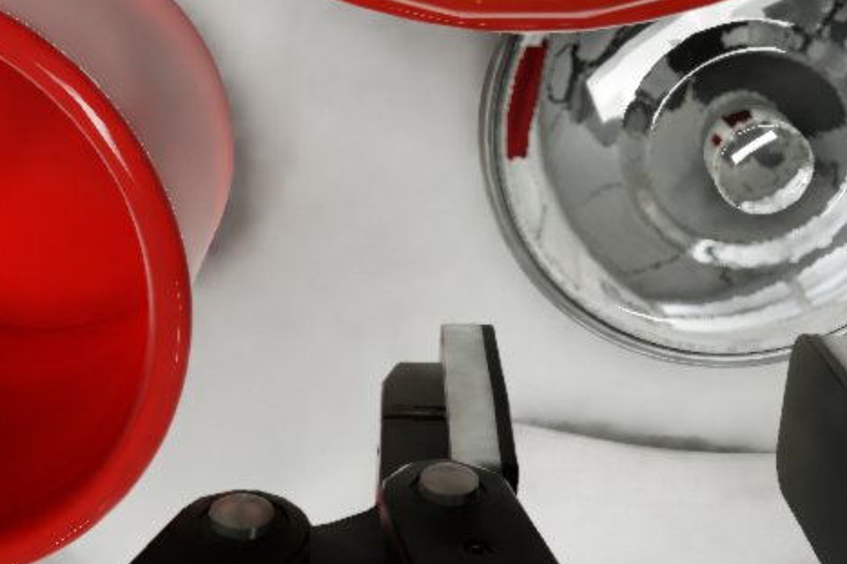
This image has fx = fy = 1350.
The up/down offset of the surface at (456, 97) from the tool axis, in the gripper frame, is 16 mm up.
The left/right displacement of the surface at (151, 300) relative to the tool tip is 62 mm to the left.
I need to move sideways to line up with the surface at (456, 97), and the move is 17 mm to the left.
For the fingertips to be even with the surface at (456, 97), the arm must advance 90 mm.
